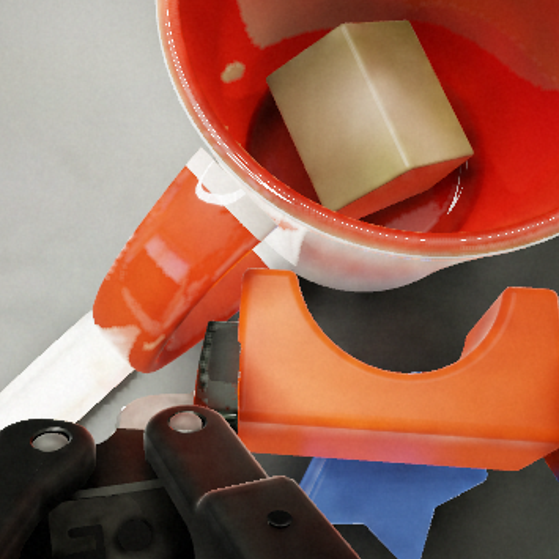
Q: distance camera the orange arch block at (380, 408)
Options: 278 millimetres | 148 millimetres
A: 148 millimetres
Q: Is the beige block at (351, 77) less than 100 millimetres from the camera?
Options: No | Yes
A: No
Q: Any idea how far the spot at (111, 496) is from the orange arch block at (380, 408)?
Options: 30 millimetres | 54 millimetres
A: 54 millimetres
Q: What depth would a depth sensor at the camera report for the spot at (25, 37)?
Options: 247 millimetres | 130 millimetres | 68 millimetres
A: 247 millimetres
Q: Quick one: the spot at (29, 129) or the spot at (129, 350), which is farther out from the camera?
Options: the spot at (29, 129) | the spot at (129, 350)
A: the spot at (29, 129)
